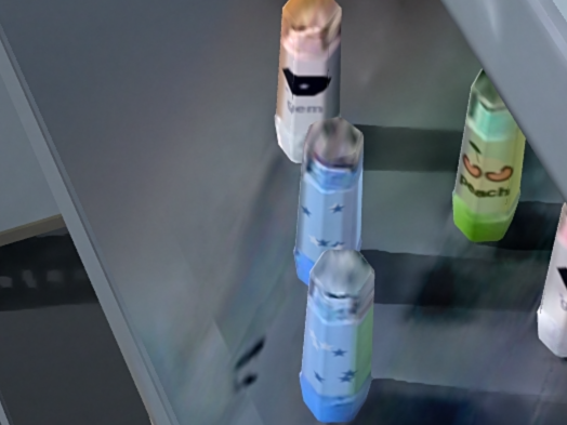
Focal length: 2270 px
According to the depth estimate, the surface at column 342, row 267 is 0.701 m from the camera.
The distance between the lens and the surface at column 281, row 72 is 0.791 m.
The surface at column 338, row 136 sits 0.733 m from the camera.
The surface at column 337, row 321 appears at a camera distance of 0.705 m.
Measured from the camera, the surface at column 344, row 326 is 0.707 m away.
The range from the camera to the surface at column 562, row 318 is 0.750 m.
